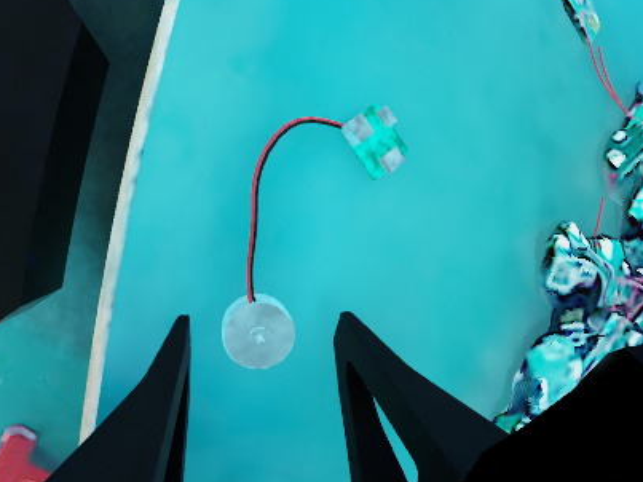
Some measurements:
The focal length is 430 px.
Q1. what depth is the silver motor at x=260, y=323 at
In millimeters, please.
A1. approximately 137 millimeters

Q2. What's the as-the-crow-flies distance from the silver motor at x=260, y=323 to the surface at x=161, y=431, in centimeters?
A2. approximately 6.8 centimeters

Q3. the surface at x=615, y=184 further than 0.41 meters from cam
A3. nope

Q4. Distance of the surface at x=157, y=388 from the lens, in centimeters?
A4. approximately 8.3 centimeters

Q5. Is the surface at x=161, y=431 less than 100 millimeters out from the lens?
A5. yep

